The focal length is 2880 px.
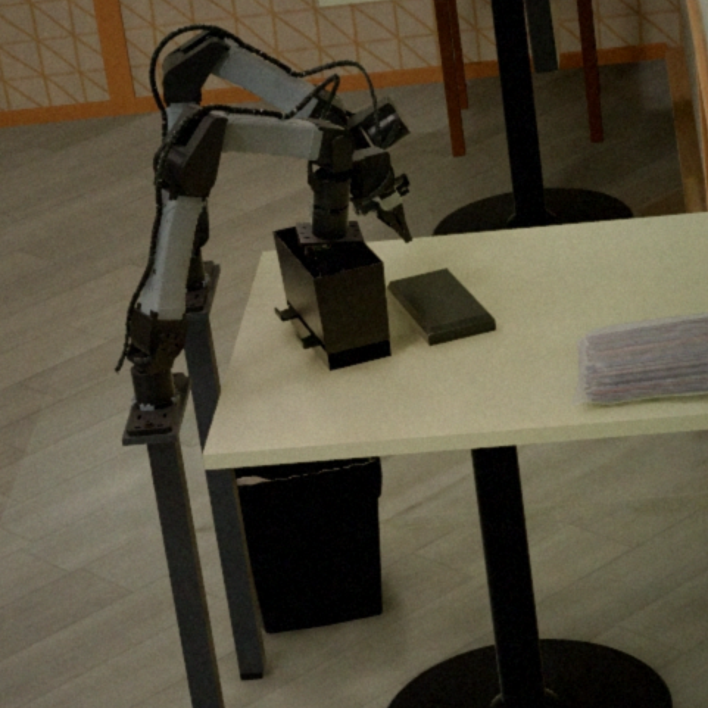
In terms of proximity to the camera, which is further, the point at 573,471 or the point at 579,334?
the point at 573,471

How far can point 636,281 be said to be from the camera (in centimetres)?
469.1

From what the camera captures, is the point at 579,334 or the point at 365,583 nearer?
the point at 579,334

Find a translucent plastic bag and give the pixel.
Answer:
(683, 370)

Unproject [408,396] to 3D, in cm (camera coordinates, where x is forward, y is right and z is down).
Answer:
(440.0, 8.3, 6.5)

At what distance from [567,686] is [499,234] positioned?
0.787m

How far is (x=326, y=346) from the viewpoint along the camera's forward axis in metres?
4.507

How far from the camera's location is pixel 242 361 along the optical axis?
460.4 centimetres

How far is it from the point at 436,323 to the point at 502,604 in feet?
1.728

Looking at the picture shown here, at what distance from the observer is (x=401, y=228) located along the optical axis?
4757 mm

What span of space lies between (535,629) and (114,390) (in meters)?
1.824

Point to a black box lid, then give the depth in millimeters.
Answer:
(420,298), 4669 millimeters

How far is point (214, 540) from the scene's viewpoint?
5.668m

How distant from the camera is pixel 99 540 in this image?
5733 mm

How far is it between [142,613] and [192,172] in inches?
53.99

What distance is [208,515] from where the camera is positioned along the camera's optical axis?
18.935ft

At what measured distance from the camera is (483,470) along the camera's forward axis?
15.373 feet

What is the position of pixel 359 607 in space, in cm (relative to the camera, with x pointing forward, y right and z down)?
(529.2, 1.1, 46.6)

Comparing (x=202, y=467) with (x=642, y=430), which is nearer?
(x=642, y=430)
